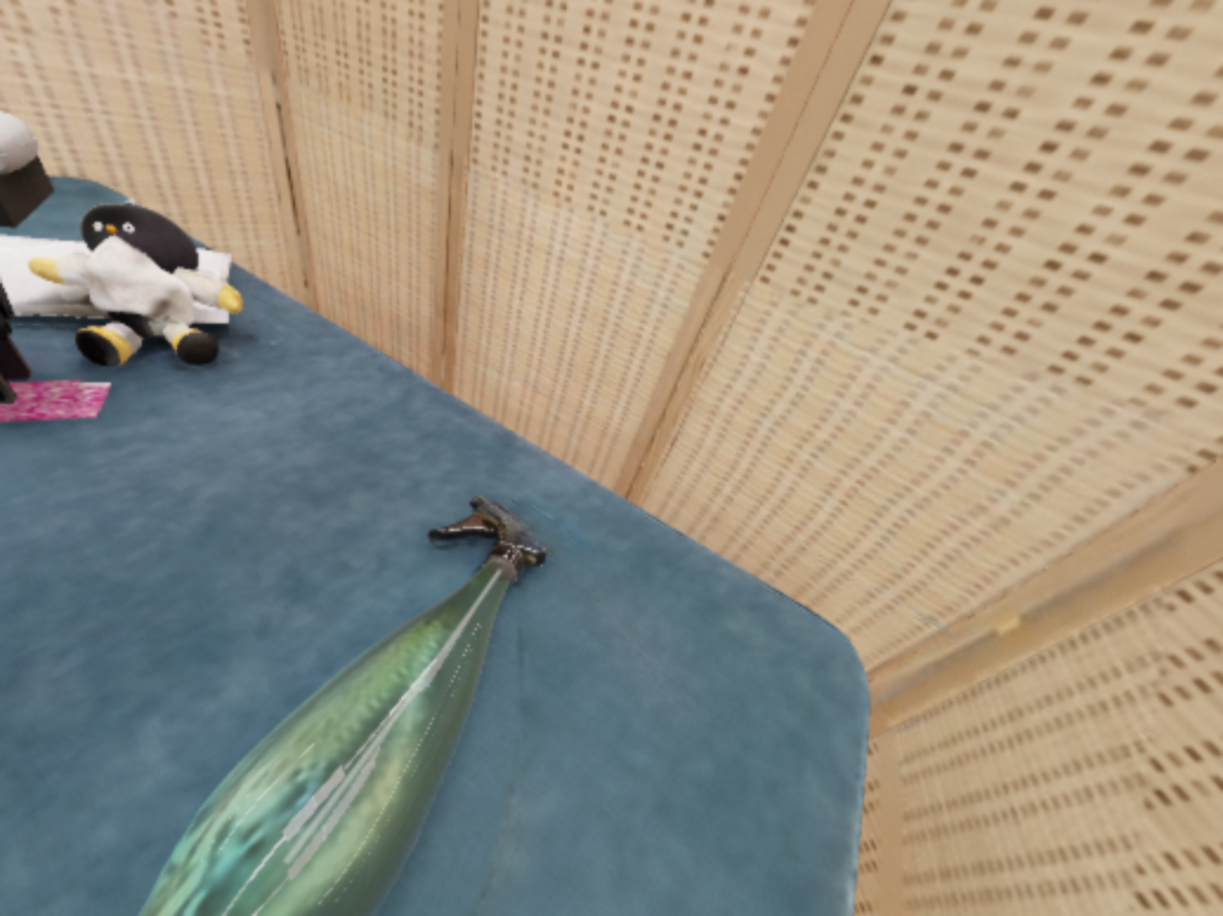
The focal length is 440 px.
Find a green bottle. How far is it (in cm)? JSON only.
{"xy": [265, 893], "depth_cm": 15.1}
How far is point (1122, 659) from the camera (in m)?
0.431
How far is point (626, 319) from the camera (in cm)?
68.3
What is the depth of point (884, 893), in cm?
62.2
